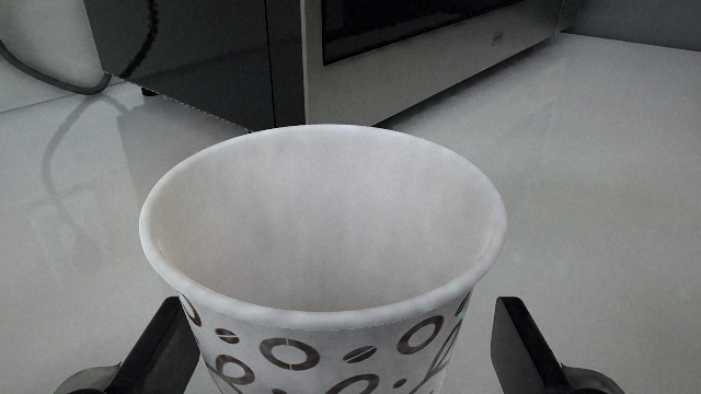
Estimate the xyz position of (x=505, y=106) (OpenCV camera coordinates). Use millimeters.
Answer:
(163, -95, 494)

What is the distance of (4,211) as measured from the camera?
0.32 metres

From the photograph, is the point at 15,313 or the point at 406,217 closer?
the point at 406,217

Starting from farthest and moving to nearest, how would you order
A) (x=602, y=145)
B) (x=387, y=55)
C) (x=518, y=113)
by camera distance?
(x=518, y=113) → (x=602, y=145) → (x=387, y=55)

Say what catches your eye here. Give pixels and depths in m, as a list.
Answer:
- power cord (4,54): 0.442 m
- white patterned paper cup (329,264): 0.177 m

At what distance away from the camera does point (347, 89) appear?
34.8cm

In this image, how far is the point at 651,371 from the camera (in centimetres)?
20.9

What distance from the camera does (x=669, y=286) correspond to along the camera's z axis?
257mm

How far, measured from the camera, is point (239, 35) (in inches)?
13.25

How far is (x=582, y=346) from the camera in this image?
0.725ft

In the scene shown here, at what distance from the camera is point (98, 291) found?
0.825ft

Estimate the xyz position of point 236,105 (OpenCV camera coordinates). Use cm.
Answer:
(-9.1, -7.3, 37.4)

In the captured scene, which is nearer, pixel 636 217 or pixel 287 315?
pixel 287 315

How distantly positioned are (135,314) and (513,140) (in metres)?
0.33

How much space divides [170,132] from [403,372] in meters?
0.39

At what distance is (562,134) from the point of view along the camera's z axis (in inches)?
17.05

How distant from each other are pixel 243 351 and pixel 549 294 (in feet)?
0.66

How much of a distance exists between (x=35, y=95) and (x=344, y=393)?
52.9 cm
